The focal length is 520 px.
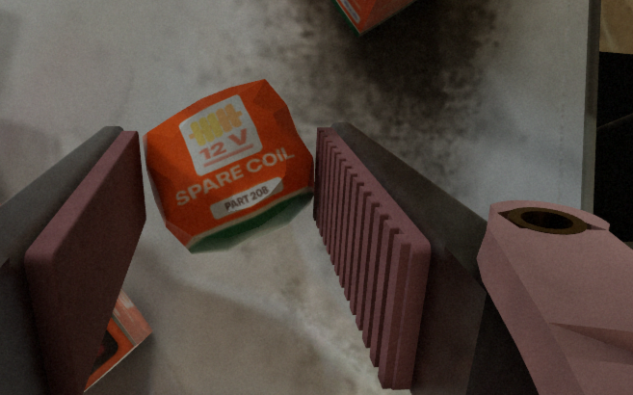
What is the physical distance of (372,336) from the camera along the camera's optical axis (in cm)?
6.7

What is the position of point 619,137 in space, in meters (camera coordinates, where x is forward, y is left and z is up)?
(0.543, -0.283, 0.055)

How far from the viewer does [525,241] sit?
43mm

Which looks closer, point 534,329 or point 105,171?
point 534,329

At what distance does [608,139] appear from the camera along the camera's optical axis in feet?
1.83

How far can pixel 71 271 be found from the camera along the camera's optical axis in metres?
0.06

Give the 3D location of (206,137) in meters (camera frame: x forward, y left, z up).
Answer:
(0.099, 0.021, 0.011)

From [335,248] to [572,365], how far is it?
6.2cm

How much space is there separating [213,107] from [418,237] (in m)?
0.06

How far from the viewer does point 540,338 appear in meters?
0.03

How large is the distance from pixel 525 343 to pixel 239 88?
0.08 metres

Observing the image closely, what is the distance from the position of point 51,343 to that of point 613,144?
1.935 feet

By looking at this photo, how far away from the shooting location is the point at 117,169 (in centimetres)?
8.1

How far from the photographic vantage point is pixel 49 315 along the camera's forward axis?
5.1 centimetres

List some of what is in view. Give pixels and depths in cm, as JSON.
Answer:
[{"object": "orange package", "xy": [196, 167], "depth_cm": 9.7}]

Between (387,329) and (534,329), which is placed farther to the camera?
(387,329)

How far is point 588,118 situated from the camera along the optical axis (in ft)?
0.93
